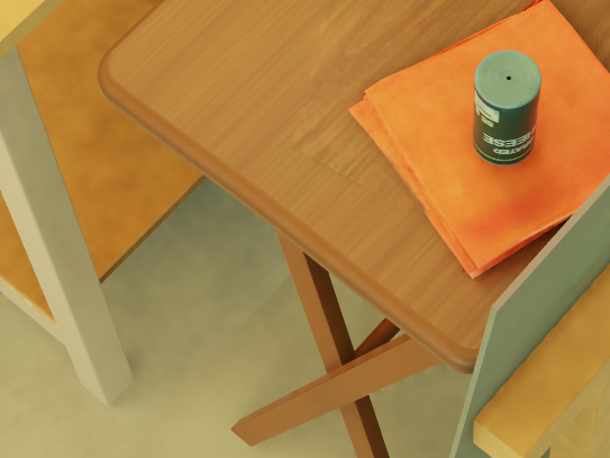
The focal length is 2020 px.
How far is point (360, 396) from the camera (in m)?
1.541
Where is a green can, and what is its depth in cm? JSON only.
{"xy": [498, 122], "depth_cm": 121.7}
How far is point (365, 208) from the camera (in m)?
1.265
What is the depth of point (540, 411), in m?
1.249
